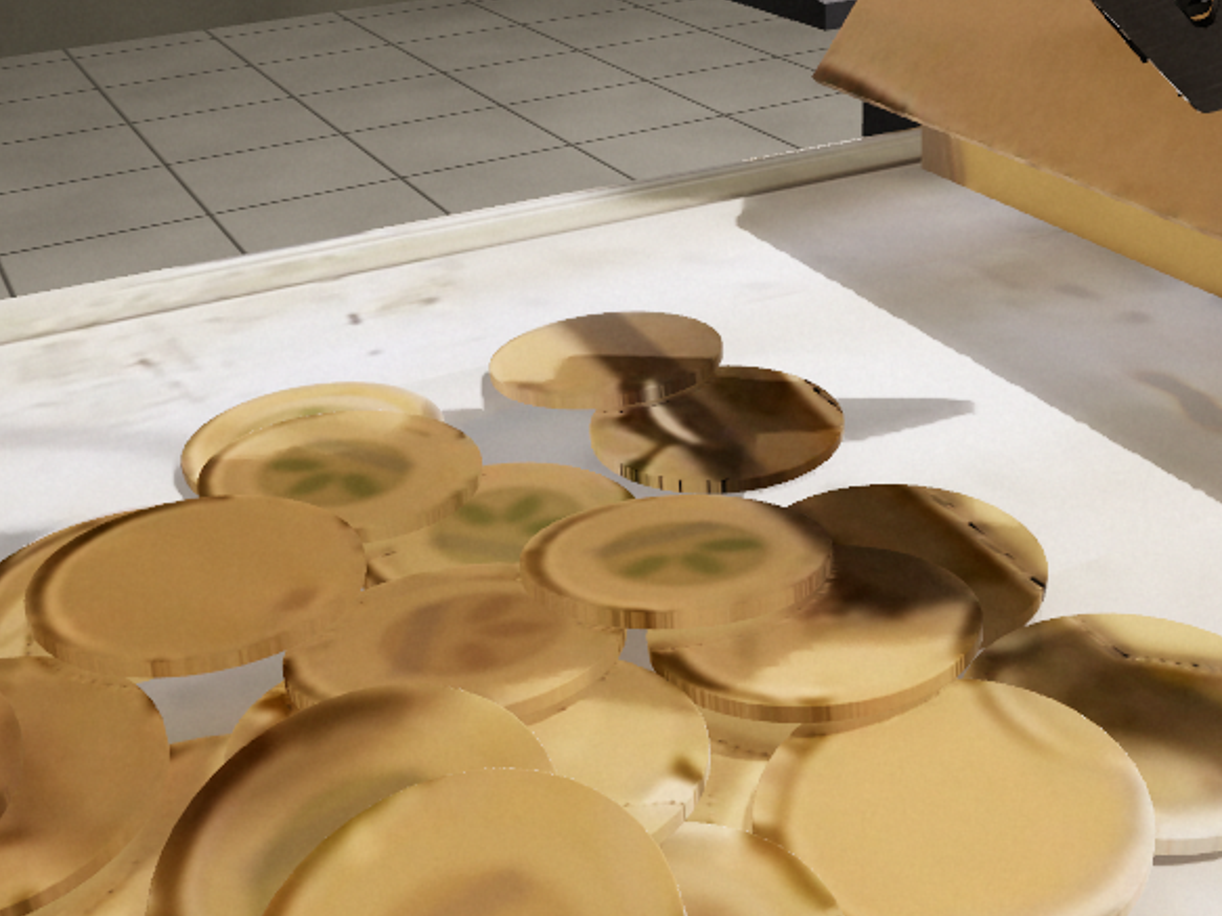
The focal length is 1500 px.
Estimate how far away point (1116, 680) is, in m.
0.240
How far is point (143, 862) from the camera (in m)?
0.209
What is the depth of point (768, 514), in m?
0.279
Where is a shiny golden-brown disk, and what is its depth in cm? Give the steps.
Location: (655, 367)
Edge pixels: (488, 371), (723, 349)
Size in pixels = sqrt((723 - 488)^2 + (371 - 349)^2) = 236 px
Physical size: about 5.4 cm
Distance from the camera = focal length * physical size / size in pixels = 1500 * 5.4 / 236 = 34.3 cm
